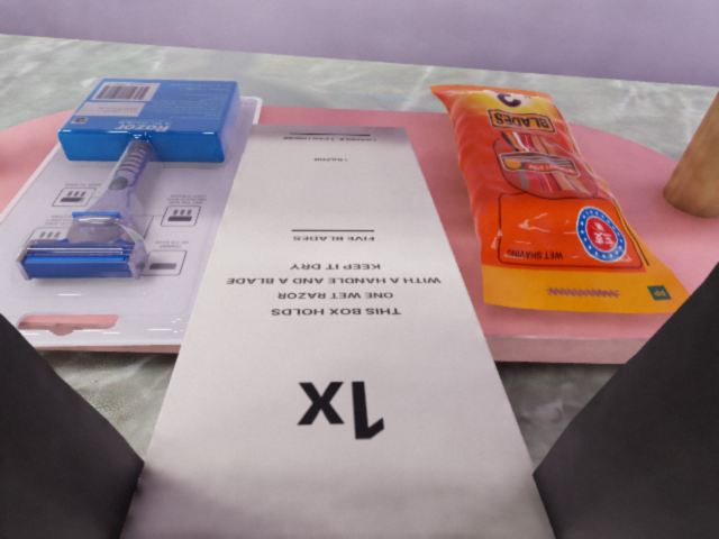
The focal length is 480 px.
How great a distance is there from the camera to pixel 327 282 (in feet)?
0.33

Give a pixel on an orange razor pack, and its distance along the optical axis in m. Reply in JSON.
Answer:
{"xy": [520, 148], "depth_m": 0.228}

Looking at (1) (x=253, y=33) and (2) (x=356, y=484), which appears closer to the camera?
(2) (x=356, y=484)

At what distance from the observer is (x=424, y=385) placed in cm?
8.0

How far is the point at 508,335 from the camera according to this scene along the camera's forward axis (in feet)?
0.58

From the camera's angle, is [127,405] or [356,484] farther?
[127,405]

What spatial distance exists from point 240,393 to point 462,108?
0.738 ft

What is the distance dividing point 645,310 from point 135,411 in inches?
7.36

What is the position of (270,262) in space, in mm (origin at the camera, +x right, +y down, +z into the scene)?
(-20, -2, 106)

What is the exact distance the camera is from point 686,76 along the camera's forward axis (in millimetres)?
451

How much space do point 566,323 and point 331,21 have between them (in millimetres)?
373

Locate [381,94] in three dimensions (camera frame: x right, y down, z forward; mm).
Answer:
(17, -139, 384)

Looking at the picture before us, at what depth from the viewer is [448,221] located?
0.737ft

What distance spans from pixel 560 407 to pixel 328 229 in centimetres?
12.4

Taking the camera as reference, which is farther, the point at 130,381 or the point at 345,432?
the point at 130,381

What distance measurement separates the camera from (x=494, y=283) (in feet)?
0.58

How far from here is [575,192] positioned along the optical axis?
0.658 feet

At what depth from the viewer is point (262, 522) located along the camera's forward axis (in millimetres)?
61
